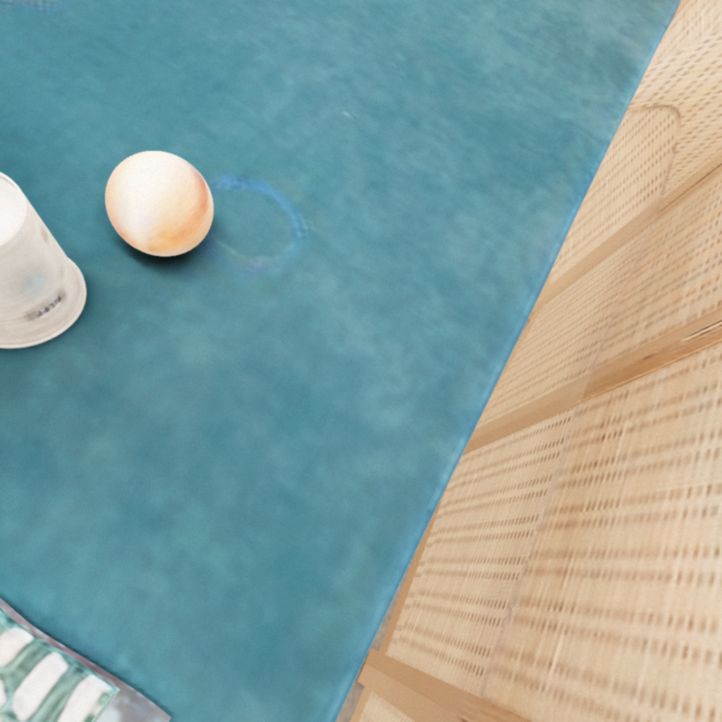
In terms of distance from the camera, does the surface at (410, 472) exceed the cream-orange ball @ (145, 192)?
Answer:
Yes.
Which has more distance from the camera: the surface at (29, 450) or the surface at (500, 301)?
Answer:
The surface at (500, 301) is further.
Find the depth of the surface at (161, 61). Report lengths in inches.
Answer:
Approximately 16.0 inches.
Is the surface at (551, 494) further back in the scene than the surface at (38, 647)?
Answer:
Yes.
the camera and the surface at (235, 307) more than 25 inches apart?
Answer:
No.
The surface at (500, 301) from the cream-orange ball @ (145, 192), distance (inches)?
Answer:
Around 10.7 inches, point to point.
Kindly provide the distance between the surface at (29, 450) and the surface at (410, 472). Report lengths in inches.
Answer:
Approximately 8.9 inches.
